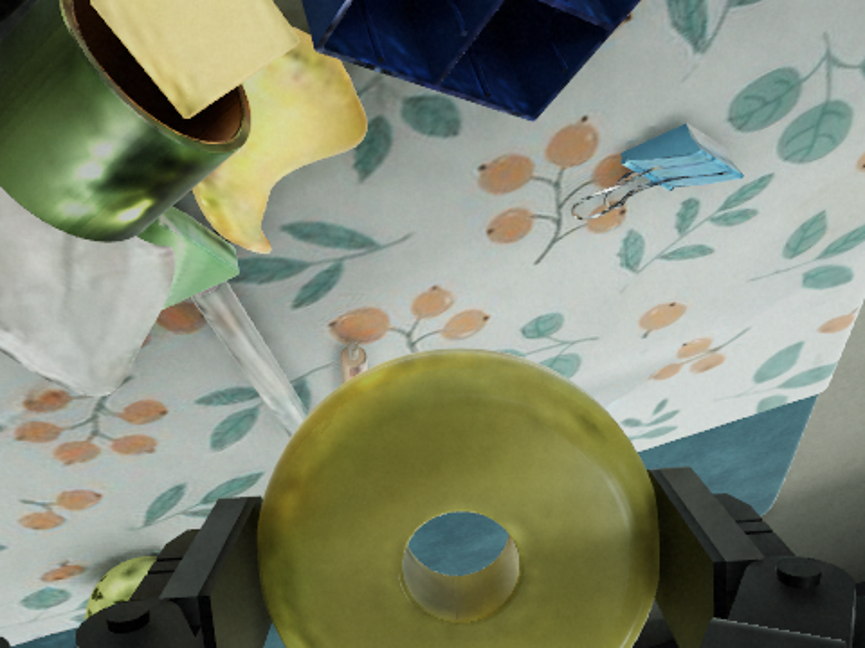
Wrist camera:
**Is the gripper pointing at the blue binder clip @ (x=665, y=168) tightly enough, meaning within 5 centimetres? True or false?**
False.

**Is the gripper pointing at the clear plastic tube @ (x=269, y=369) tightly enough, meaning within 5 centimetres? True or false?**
False.

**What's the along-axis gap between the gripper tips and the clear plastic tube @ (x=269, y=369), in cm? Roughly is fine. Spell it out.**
Twenty-four centimetres.

